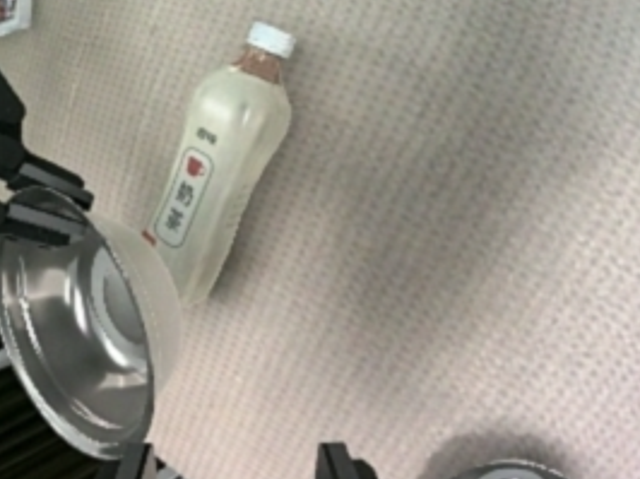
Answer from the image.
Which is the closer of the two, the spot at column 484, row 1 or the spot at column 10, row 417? The spot at column 484, row 1
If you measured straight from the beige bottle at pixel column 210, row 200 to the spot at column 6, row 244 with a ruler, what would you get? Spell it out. One hundred forty-six millimetres
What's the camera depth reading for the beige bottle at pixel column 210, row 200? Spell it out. Three hundred thirty-four millimetres
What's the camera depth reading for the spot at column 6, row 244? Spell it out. Two hundred fourteen millimetres
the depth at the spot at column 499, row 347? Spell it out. Three hundred twenty-six millimetres
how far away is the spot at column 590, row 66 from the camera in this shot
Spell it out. Two hundred seventy-eight millimetres
